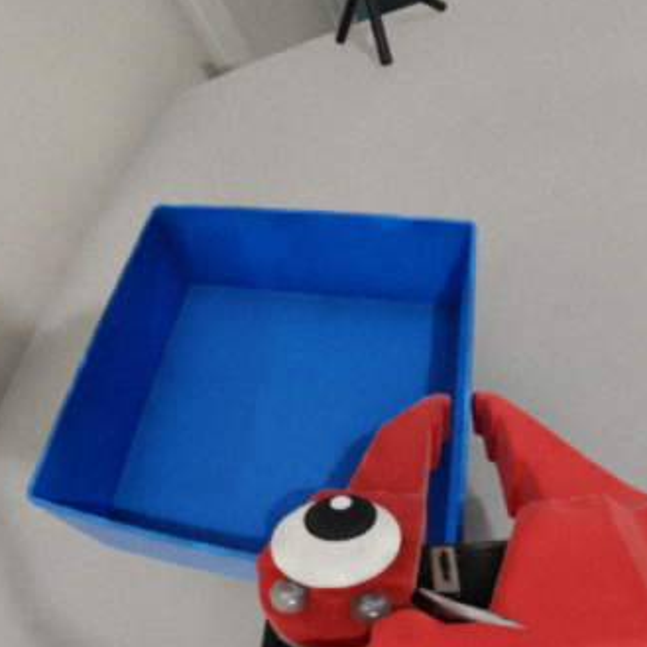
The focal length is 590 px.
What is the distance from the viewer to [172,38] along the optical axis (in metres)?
0.641

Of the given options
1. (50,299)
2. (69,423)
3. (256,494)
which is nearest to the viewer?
(69,423)

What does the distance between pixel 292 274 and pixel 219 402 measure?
5.2 cm

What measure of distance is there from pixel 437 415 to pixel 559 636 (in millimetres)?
79

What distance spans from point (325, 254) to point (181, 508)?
0.096m

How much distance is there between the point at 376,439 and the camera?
125 mm

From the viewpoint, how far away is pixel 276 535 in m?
0.070

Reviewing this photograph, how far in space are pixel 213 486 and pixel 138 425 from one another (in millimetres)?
36

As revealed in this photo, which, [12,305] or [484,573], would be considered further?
[12,305]

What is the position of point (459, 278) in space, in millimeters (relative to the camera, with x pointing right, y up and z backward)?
(46, 15, -195)

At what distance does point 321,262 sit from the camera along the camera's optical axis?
0.202 meters

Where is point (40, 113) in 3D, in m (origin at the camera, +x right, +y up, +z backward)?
(-0.243, 0.168, -0.435)

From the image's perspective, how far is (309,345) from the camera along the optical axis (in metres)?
0.205

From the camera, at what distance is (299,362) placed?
20.1 centimetres

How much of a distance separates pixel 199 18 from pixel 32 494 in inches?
27.63

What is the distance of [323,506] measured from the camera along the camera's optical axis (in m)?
0.073

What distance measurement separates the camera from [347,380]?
0.195m

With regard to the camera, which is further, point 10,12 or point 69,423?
point 10,12

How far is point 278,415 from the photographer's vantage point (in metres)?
0.190

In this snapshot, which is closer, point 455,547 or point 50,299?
point 455,547

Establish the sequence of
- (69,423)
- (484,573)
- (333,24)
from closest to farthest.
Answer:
1. (484,573)
2. (69,423)
3. (333,24)

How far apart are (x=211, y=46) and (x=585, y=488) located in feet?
2.481

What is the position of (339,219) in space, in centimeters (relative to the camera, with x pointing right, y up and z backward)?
(0.5, 3.3, -18.3)
